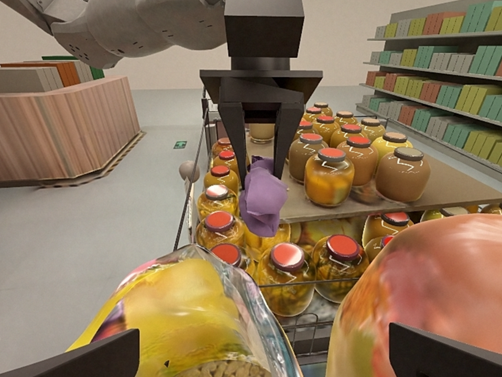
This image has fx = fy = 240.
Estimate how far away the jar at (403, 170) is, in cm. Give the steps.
Real size: about 14.9 cm
Edge pixels: (394, 200), (411, 148)
Size in pixels = sqrt((411 - 394)^2 + (200 - 148)^2) = 55 px
Depth = focal length * real size / size in pixels = 240 * 14.9 / 55 = 65.0 cm
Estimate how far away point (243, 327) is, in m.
0.273
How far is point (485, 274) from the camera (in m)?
0.161
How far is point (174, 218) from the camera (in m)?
1.884
